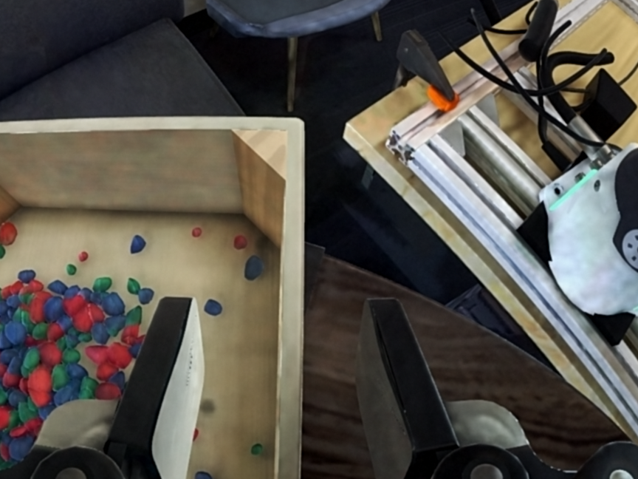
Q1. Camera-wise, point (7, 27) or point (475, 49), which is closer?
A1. point (475, 49)

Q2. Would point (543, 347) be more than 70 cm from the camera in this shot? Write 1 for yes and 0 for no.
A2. 0

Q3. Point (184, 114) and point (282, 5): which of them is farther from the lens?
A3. point (282, 5)

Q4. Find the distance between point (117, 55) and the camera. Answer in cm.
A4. 99.6

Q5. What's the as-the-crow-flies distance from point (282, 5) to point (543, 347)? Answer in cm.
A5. 113.0

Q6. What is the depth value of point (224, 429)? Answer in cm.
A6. 13.3

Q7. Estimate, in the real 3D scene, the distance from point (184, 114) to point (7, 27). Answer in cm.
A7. 50.6

